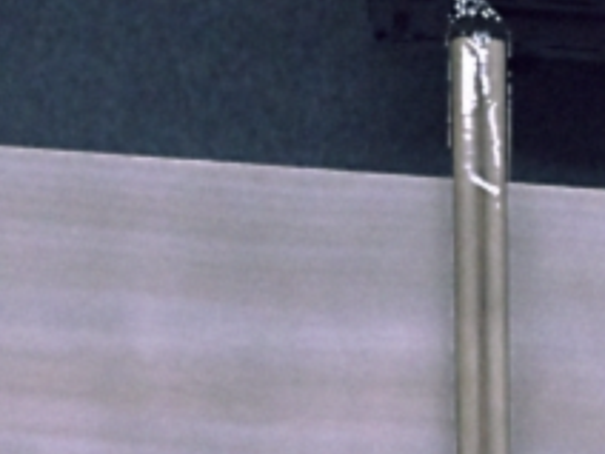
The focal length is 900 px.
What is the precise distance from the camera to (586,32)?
1.532 ft

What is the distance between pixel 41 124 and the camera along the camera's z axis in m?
0.782

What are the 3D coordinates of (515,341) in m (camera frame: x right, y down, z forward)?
(0.045, 0.024, 0.186)

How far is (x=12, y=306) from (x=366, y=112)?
23.01 inches

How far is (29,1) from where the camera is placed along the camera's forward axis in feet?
2.572

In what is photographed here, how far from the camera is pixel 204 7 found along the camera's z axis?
0.771m

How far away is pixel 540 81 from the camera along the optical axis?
0.744m

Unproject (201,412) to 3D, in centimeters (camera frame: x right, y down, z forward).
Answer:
(-2.1, 4.0, 19.1)

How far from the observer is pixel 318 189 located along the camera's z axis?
19.0 centimetres

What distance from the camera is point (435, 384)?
0.187 m

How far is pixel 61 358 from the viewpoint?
19.4 centimetres

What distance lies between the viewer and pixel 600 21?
1.559 ft

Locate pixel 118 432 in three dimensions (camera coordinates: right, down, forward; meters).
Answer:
(-0.039, 0.044, 0.193)
